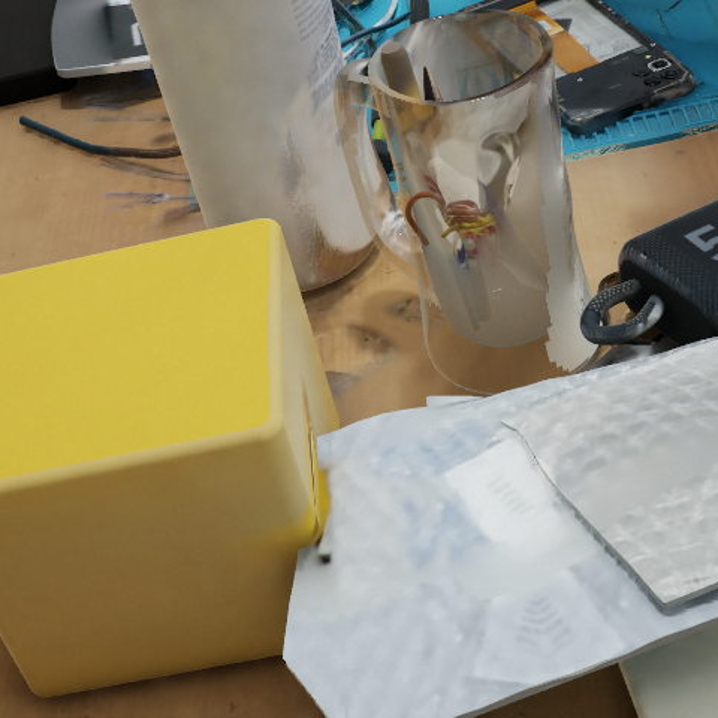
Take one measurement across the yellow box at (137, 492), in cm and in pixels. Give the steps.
Physical size ≈ 15.9 cm
Opposite edges: (86, 255), (177, 673)
Size in the image = sqrt((177 - 86)^2 + (673 - 255)^2) = 428 px
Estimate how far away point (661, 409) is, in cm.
49.5
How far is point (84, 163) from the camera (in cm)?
84.1
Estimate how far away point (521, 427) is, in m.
0.513
